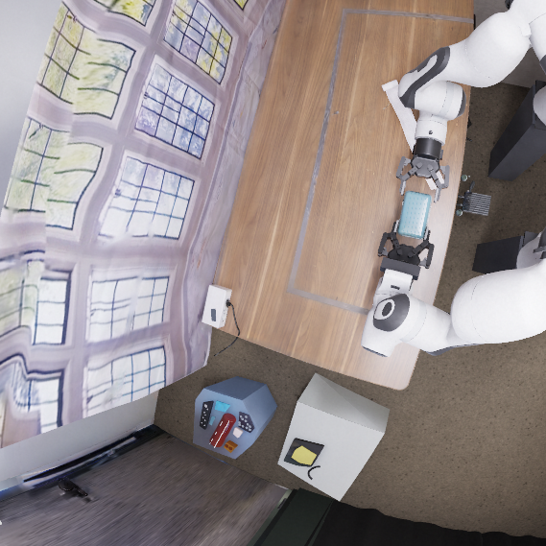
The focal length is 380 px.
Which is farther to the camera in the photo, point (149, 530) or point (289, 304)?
point (149, 530)

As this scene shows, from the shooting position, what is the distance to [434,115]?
87.4 centimetres

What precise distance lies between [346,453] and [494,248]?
4.011 feet

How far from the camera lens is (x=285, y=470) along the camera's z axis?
2228mm

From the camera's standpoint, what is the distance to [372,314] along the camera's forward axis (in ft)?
2.762

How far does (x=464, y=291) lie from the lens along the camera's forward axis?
0.542m

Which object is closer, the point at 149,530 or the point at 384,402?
the point at 149,530

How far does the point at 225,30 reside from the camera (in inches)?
37.11

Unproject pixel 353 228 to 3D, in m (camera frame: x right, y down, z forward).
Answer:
(0.255, -0.135, 1.178)

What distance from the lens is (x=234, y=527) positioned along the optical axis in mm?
1774

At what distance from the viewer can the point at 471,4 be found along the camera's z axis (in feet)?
3.167

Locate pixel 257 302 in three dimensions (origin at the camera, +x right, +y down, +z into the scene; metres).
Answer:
(-0.052, 0.103, 1.306)

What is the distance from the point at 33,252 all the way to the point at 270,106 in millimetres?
957

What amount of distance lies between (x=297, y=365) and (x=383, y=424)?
0.607 metres

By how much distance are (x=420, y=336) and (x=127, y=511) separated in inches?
70.75

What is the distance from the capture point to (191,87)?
2.931ft
